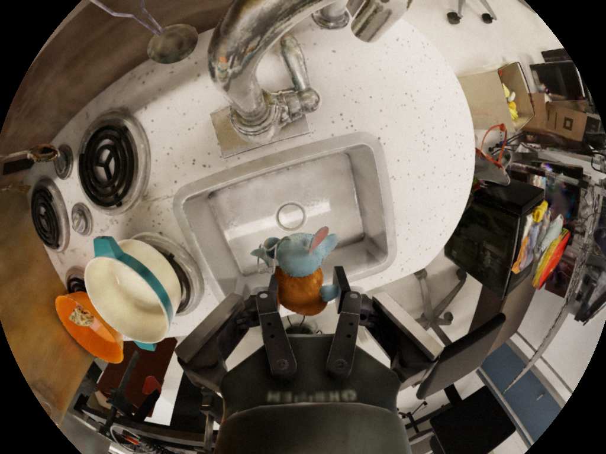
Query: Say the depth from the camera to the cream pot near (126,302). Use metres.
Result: That's 0.227 m.
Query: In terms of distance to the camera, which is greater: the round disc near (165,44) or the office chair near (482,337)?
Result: The office chair.
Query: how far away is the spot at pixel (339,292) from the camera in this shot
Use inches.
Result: About 5.7 in from the camera.
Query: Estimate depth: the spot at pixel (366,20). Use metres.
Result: Roughly 0.071 m.
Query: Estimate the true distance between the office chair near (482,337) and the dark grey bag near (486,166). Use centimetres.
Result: Around 68.9 cm.
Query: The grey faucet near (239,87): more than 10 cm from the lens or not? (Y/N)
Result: N.
